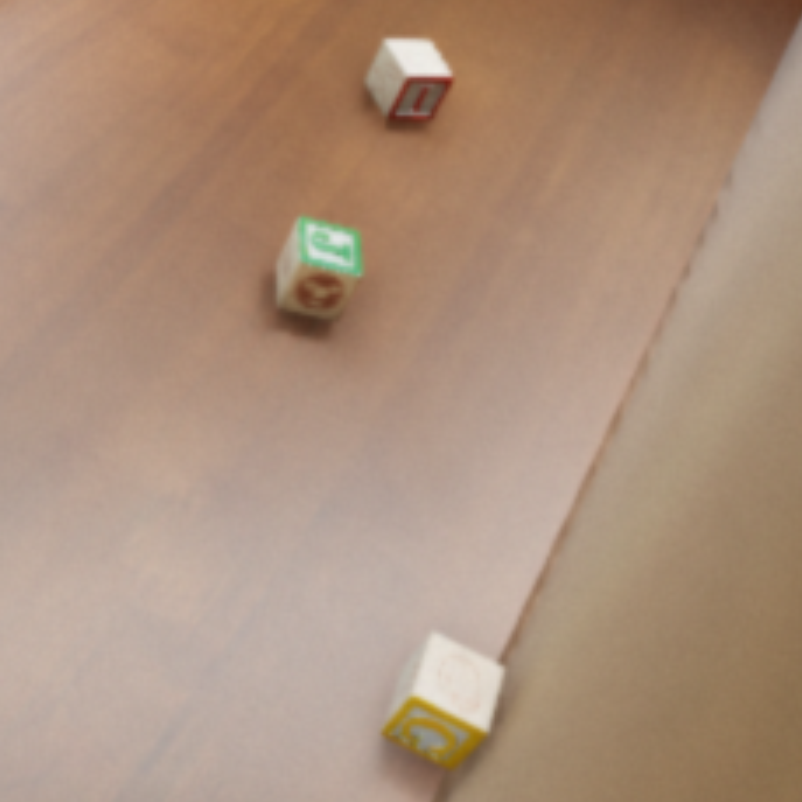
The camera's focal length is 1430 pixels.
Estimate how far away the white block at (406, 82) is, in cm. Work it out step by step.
Real size ≈ 4.6 cm
Edge pixels: (389, 118), (427, 42)
Size in the image = √((427 − 389)² + (118 − 42)²) = 85 px
Depth = focal length × real size / size in the image = 1430 × 4.6 / 85 = 77.4 cm
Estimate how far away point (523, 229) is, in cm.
73.6
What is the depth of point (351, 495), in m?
0.585
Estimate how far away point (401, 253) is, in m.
0.694
